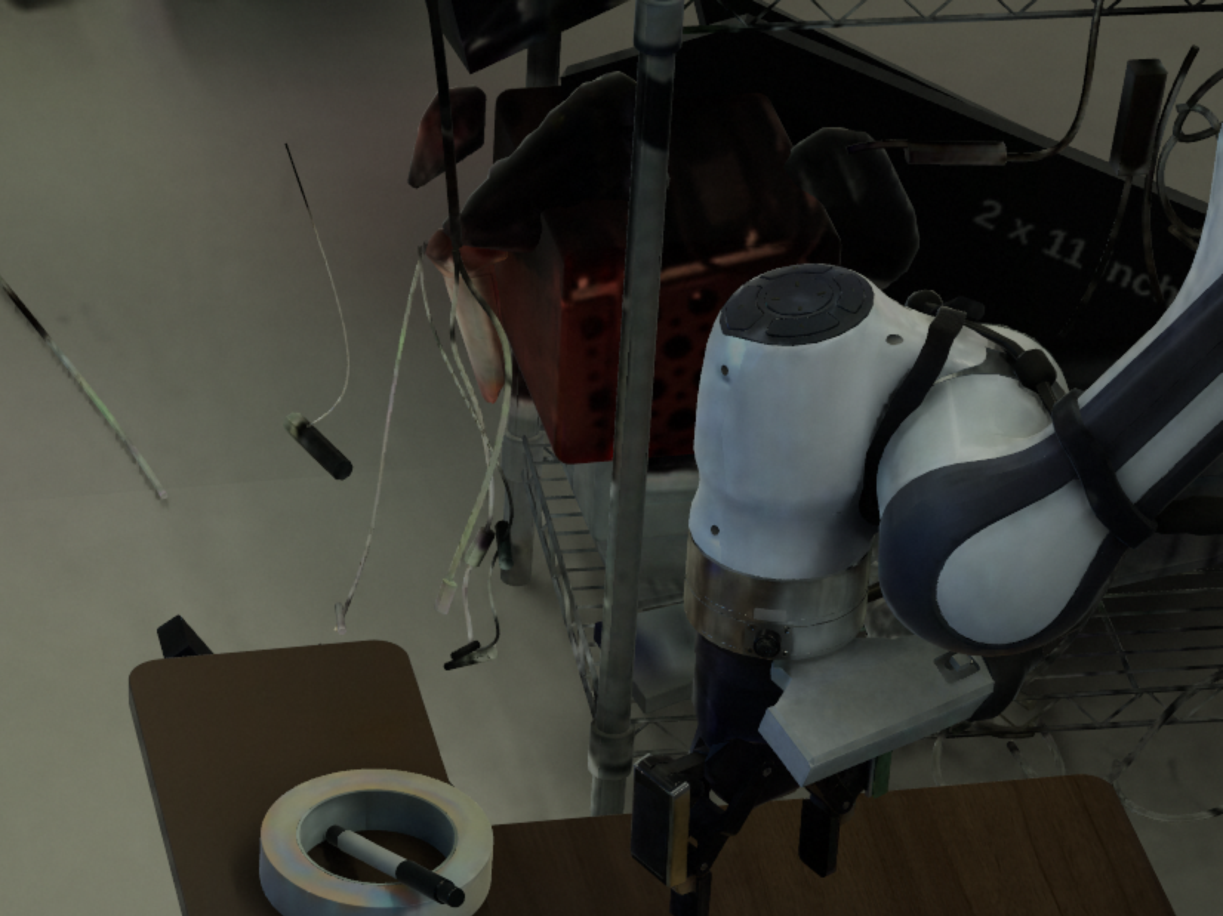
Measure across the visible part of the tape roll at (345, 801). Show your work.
Real size ≈ 11.3 cm
Edges: (260, 858), (493, 858)
Size in the image = 493 − 260 = 233 px
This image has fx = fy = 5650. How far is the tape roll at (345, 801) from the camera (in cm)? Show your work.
Distance from the camera = focal length × real size / size in the image = 5650 × 11.3 / 233 = 274.0 cm
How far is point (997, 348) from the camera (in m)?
2.630
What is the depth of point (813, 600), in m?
2.656
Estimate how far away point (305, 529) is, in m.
4.550
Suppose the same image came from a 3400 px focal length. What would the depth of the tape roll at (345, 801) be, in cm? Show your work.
Distance from the camera = focal length × real size / size in the image = 3400 × 11.3 / 233 = 164.9 cm
